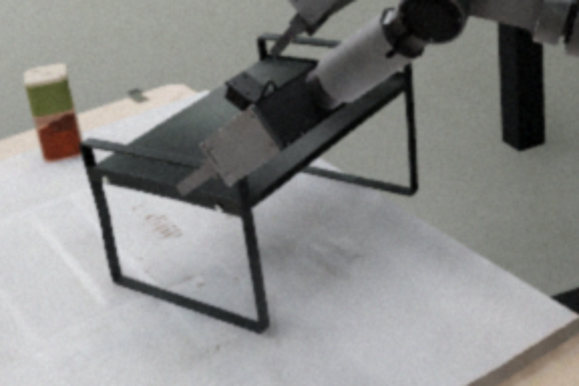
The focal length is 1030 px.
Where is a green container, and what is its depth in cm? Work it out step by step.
Pixel: (53, 127)
Endpoints: (44, 66), (64, 160)
Span in pixels = √((64 − 44)² + (160 − 66)²) = 96 px
True span ≈ 13.6 cm
Depth = focal length × true span ÷ span in pixels = 1030 × 13.6 ÷ 96 = 145.9 cm
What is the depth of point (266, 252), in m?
1.176
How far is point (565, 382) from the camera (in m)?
0.940
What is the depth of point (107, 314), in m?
1.106
